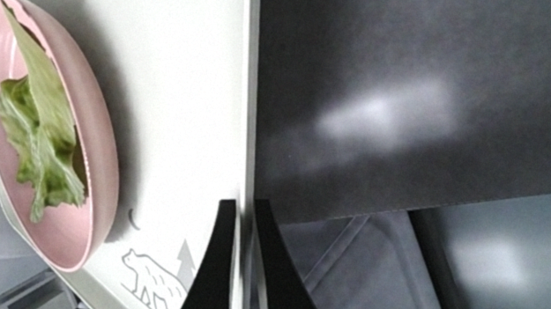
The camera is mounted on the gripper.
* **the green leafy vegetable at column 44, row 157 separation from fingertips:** 18.8 centimeters
